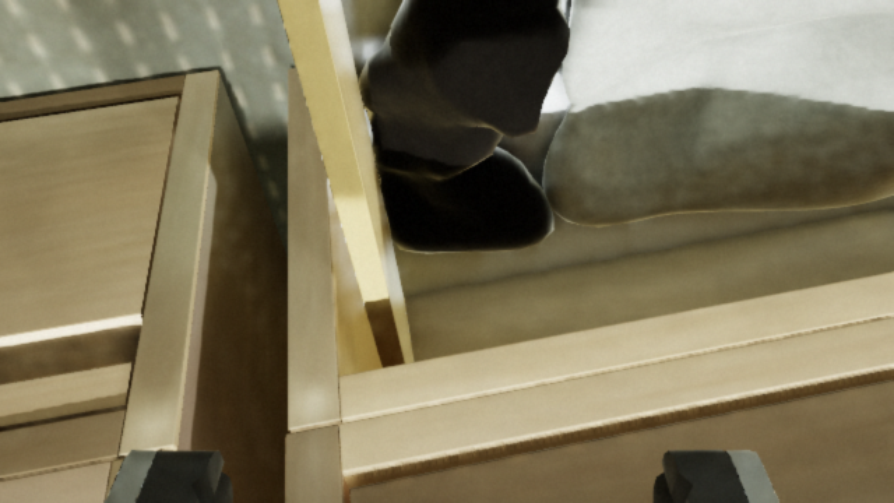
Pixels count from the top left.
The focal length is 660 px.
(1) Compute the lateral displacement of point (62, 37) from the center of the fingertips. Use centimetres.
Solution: 22cm to the left.
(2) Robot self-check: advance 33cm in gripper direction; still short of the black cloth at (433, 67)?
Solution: No.
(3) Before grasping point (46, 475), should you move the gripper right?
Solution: No.
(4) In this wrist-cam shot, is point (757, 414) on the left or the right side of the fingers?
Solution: Right.
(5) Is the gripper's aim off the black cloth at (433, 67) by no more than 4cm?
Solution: Yes.
